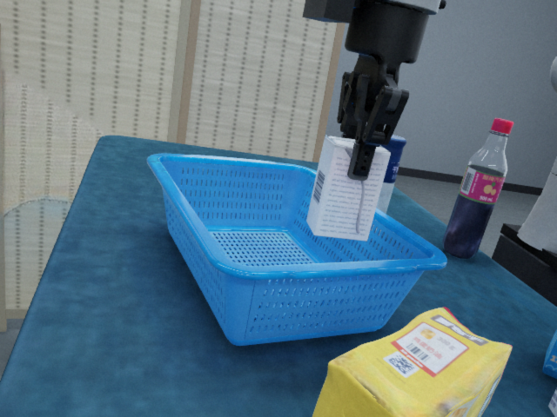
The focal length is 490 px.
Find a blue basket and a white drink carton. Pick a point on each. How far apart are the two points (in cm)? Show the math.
Blue basket: at (227, 291), depth ≈ 44.7 cm
White drink carton: at (352, 214), depth ≈ 53.6 cm
Offset across the image ≈ 14.5 cm
Depth offset = 53.6 − 44.7 = 8.9 cm
Total distance = √(offset across the image² + depth offset²) = √(14.5² + 8.9²) = 17.0 cm
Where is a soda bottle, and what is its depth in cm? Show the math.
Location: (466, 221)
Edges: (457, 257), (499, 132)
Apparent size = √((499 − 457)² + (257 − 132)²) = 132 px
Actual size ≈ 21.8 cm
Depth = focal length × actual size / apparent size = 490 × 21.8 / 132 = 80.9 cm
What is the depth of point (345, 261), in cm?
65.3
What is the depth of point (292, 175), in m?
0.780
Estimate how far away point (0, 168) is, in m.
1.333
